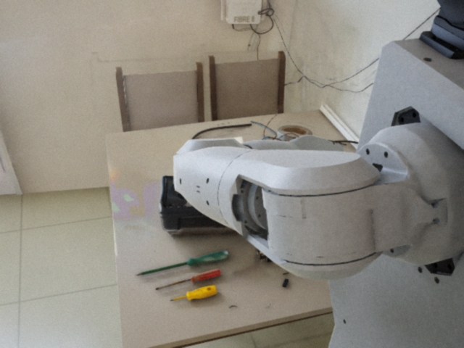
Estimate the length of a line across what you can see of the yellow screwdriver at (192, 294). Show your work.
True span ≈ 11.4 cm
Edges: (170, 300), (216, 289)
Span in the image = √((216 − 170)² + (300 − 289)²) = 47 px
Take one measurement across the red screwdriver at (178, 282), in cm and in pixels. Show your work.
True span ≈ 16.8 cm
Edges: (155, 289), (220, 271)
Span in the image = √((220 − 155)² + (289 − 271)²) = 67 px
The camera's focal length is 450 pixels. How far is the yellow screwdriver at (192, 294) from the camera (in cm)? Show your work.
Depth = focal length × true span ÷ span in the image = 450 × 11.4 ÷ 47 = 109.1 cm
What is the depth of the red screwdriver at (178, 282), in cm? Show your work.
Depth = focal length × true span ÷ span in the image = 450 × 16.8 ÷ 67 = 112.8 cm
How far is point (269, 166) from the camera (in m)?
0.467
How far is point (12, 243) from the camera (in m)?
2.248
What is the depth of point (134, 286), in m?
1.118
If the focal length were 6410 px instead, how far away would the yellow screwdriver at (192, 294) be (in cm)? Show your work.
Depth = focal length × true span ÷ span in the image = 6410 × 11.4 ÷ 47 = 1554.8 cm
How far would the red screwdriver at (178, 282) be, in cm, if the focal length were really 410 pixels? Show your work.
Depth = focal length × true span ÷ span in the image = 410 × 16.8 ÷ 67 = 102.8 cm
